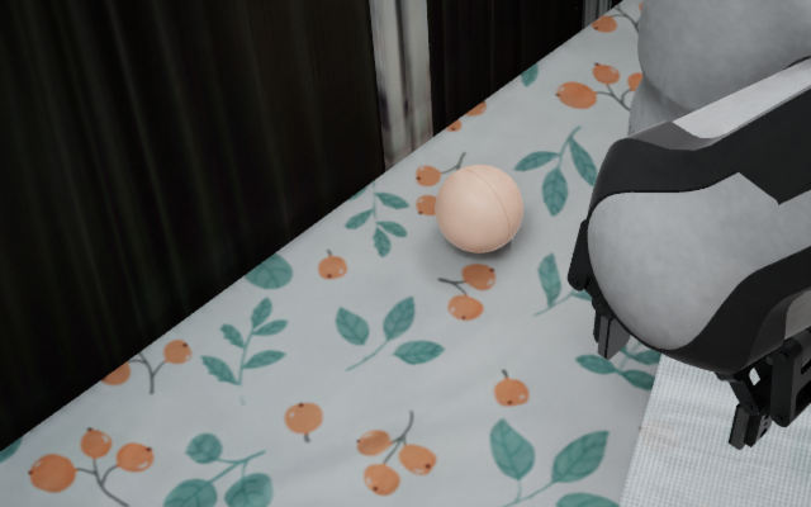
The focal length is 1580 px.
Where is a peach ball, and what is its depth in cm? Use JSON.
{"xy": [488, 219], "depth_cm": 106.3}
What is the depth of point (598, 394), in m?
1.019
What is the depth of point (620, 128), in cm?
117.7
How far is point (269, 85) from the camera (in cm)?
107.7
